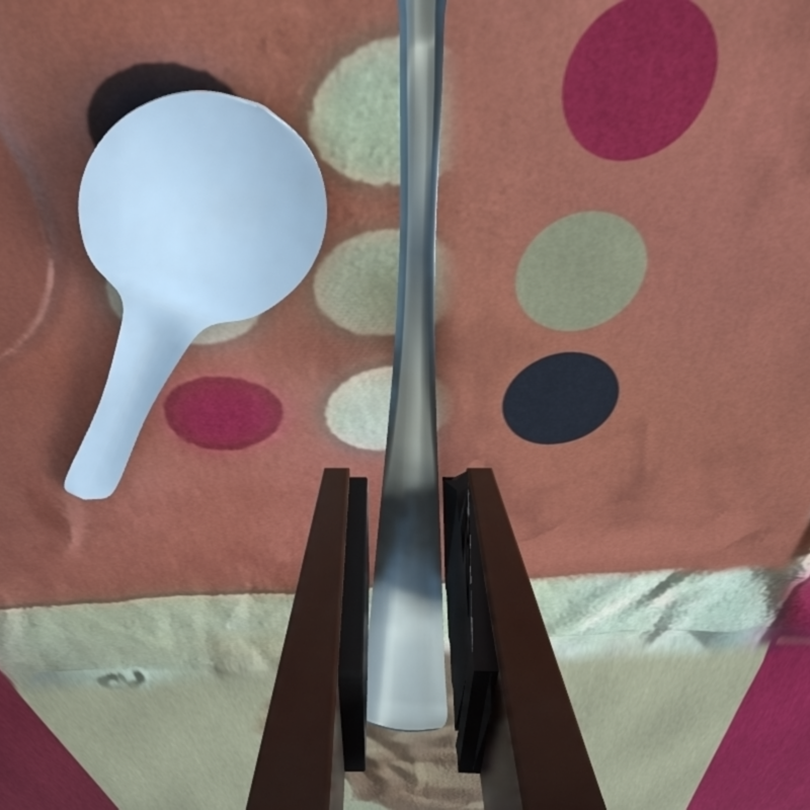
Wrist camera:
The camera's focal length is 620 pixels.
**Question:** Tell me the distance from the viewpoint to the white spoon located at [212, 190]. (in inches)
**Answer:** 6.1 in.

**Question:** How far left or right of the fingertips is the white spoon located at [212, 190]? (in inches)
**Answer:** 1.8 in to the left.

